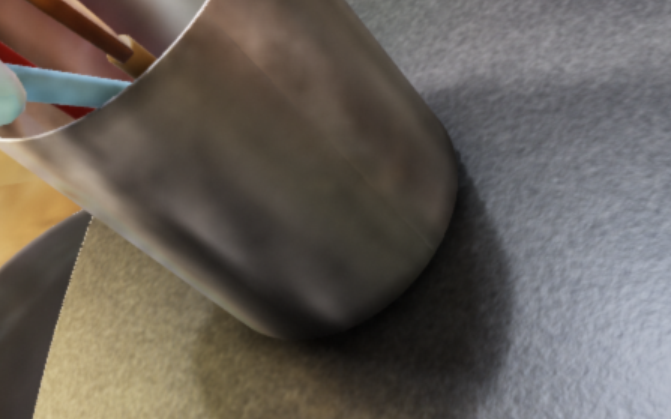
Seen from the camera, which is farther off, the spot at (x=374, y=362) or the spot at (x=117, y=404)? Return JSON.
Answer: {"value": "spot at (x=117, y=404)"}
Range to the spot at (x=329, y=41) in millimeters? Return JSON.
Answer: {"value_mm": 317}
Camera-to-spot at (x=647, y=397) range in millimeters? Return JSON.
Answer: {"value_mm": 311}
